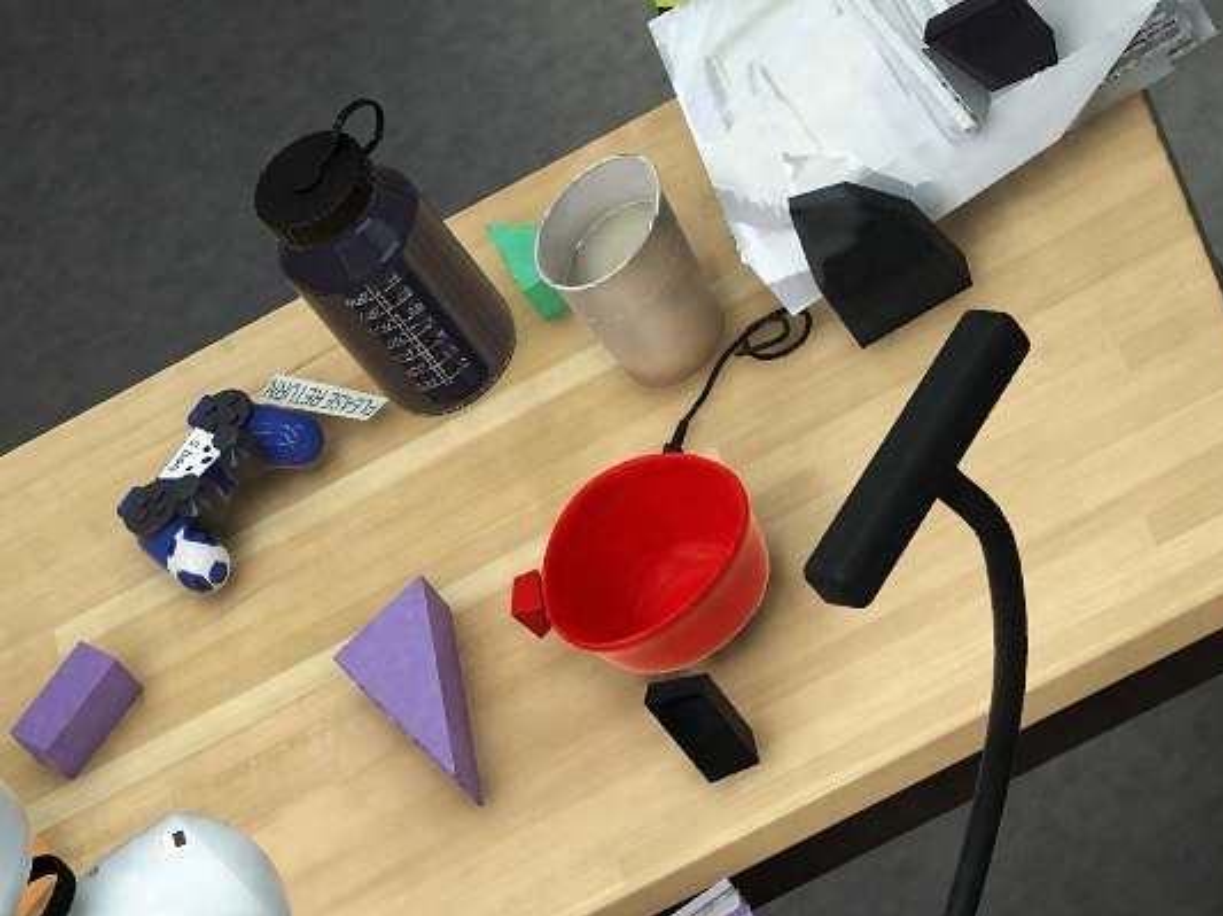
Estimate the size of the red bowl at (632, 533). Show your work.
Actual size ≈ 14.1 cm
Opposite edges: (594, 652), (724, 466)
Apparent size = √((724 − 594)² + (652 − 466)²) = 227 px
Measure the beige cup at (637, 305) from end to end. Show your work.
Actual size ≈ 14.4 cm
Opposite edges: (576, 174), (674, 385)
Apparent size = √((674 − 576)² + (385 − 174)²) = 233 px
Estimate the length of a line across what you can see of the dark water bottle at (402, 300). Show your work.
Actual size ≈ 9.8 cm
Opposite edges: (344, 348), (465, 249)
Apparent size = √((465 − 344)² + (348 − 249)²) = 156 px
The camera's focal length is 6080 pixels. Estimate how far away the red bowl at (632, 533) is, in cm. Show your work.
Distance from the camera = focal length × actual size ÷ apparent size = 6080 × 14.1 ÷ 227 = 377.7 cm
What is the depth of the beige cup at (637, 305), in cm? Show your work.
Distance from the camera = focal length × actual size ÷ apparent size = 6080 × 14.4 ÷ 233 = 375.8 cm
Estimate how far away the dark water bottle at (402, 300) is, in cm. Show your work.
Distance from the camera = focal length × actual size ÷ apparent size = 6080 × 9.8 ÷ 156 = 381.9 cm
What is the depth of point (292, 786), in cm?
374.7
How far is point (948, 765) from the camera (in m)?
3.566
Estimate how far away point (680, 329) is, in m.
3.764
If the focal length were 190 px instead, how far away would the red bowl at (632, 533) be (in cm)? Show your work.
Distance from the camera = focal length × actual size ÷ apparent size = 190 × 14.1 ÷ 227 = 11.8 cm
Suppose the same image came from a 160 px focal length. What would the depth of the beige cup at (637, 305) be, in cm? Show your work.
Distance from the camera = focal length × actual size ÷ apparent size = 160 × 14.4 ÷ 233 = 9.9 cm
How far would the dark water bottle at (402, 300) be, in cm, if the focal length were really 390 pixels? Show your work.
Distance from the camera = focal length × actual size ÷ apparent size = 390 × 9.8 ÷ 156 = 24.5 cm
